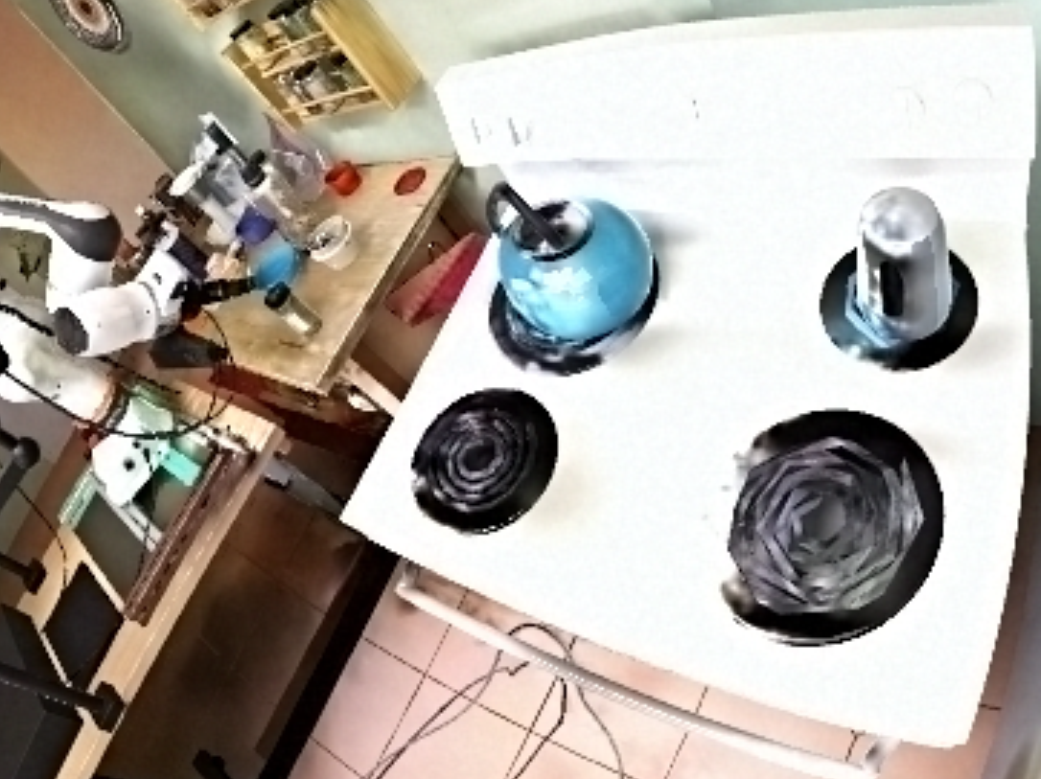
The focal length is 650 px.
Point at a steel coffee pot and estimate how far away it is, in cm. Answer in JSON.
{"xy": [895, 257], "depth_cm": 49.5}
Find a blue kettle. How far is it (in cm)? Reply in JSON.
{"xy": [579, 265], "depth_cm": 74.0}
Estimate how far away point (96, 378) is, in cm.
108.7
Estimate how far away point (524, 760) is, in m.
1.268
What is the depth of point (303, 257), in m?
1.323
